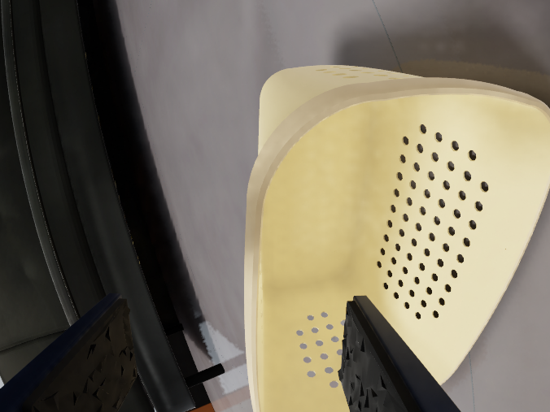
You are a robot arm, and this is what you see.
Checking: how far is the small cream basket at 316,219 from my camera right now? Estimated at 270 mm.
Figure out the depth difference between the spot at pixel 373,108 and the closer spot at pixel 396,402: 178 mm more distance.
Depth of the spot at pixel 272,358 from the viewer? The spot at pixel 272,358 sits about 244 mm away.
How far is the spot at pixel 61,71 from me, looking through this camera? It's 820 mm away.
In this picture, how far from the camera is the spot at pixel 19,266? 1152 mm.
